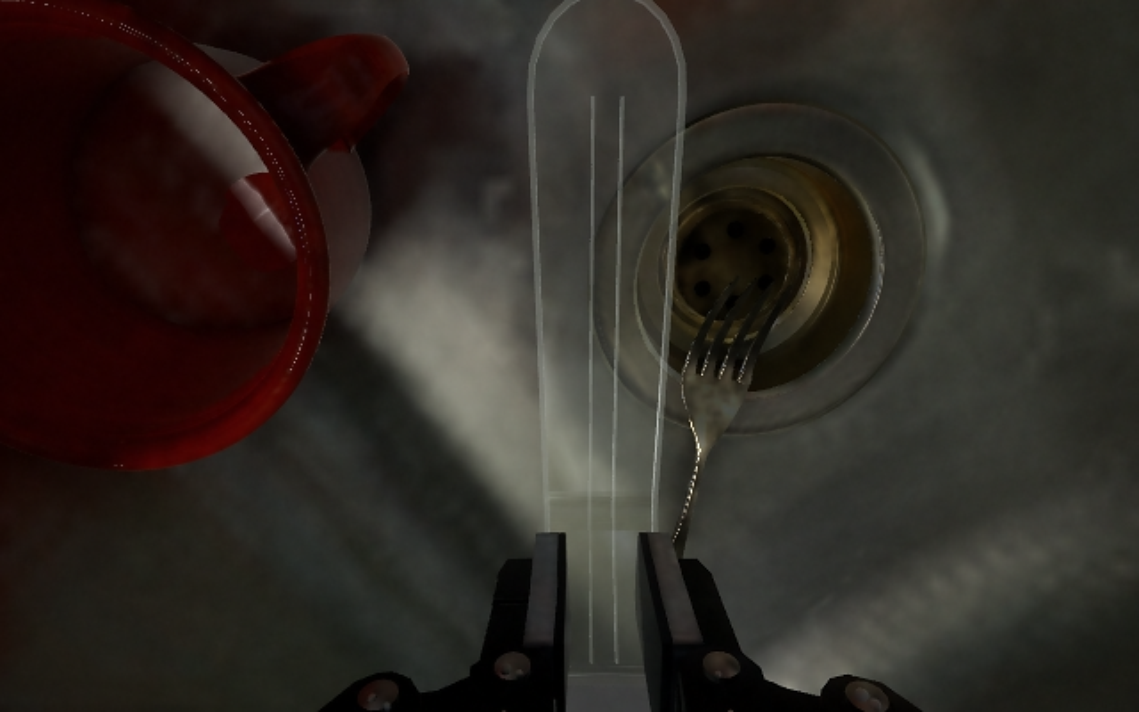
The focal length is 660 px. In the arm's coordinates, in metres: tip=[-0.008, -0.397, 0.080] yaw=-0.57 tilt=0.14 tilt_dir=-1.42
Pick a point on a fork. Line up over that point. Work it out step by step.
Fork: pixel (703, 413)
Where the gripper would land: (564, 397)
Error right in the image ~ 0.049 m
Error up in the image ~ -0.006 m
Image right, in the arm's axes = (cos(yaw), sin(yaw)) = (cos(-0.57), sin(-0.57)) = (0.842, -0.540)
Image up, in the arm's axes = (-sin(yaw), cos(yaw)) = (0.540, 0.842)
Move = error right * image right + error up * image up = 0.049 * (0.842, -0.540) + (-0.006) * (0.540, 0.842) = (0.038, -0.032) m
Target = tip + move = (-0.008, -0.397) + (0.038, -0.032) = (0.030, -0.429) m
Distance to move = sqrt(0.038**2 + (-0.032)**2) = 0.050 m
Lined up before moving (within 0.02 m)? 0.050 >= 0.02, so no
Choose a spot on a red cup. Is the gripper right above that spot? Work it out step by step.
Red cup: pixel (57, 323)
Where the gripper would land: (564, 397)
Error right in the image ~ -0.129 m
Error up in the image ~ 0.044 m
Image right, in the arm's axes = (cos(yaw), sin(yaw)) = (cos(-0.57), sin(-0.57)) = (0.842, -0.540)
Image up, in the arm's axes = (-sin(yaw), cos(yaw)) = (0.540, 0.842)
Move = error right * image right + error up * image up = -0.129 * (0.842, -0.540) + 0.044 * (0.540, 0.842) = (-0.085, 0.107) m
Target = tip + move = (-0.008, -0.397) + (-0.085, 0.107) = (-0.093, -0.290) m
Distance to move = sqrt((-0.085)**2 + 0.107**2) = 0.137 m
Lined up (within 0.02 m)? 0.137 >= 0.02, so no
